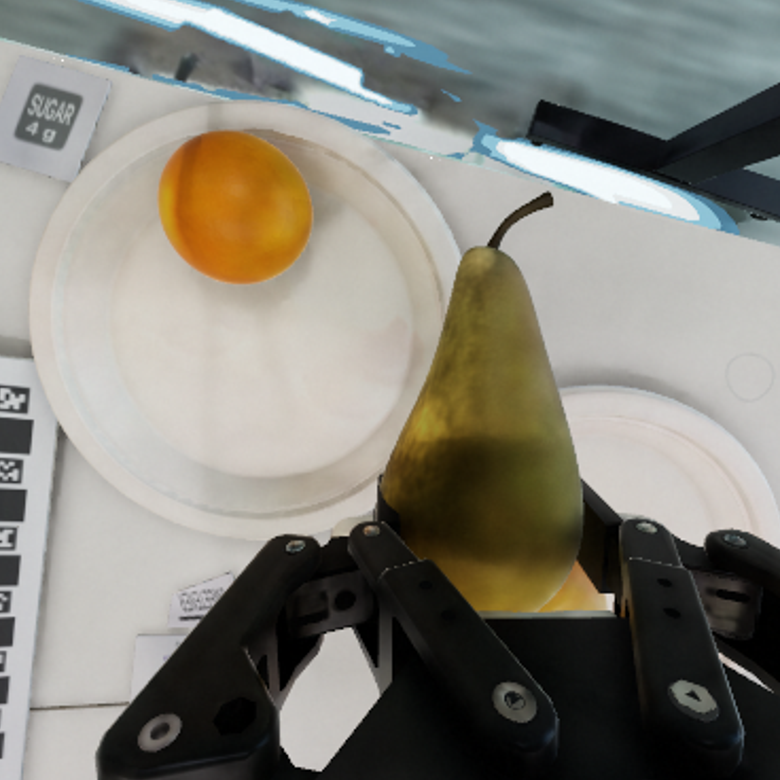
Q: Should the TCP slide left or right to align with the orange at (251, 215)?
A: Left.
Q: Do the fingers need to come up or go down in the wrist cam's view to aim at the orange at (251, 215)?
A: Up.
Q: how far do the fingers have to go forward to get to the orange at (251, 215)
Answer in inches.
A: About 1.6 in.
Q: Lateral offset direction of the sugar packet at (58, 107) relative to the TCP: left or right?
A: Left.
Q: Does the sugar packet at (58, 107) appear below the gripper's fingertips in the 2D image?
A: No.
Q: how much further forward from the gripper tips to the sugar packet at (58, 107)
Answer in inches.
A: About 3.5 in.
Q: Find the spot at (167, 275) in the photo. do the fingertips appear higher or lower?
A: Lower.
